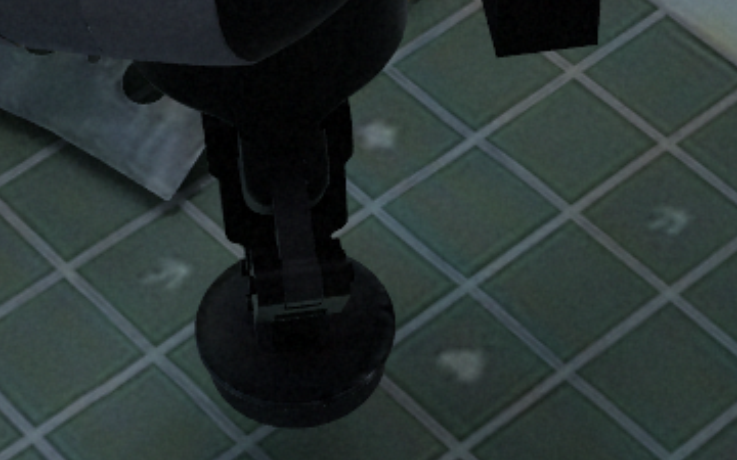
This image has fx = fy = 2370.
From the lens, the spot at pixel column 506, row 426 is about 77.6 centimeters away.
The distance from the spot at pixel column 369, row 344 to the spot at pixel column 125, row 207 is 16.0 centimeters.
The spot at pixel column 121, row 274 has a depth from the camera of 81.8 centimeters.
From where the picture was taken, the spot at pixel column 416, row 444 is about 77.1 centimeters away.
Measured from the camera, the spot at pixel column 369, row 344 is 71.0 centimeters away.
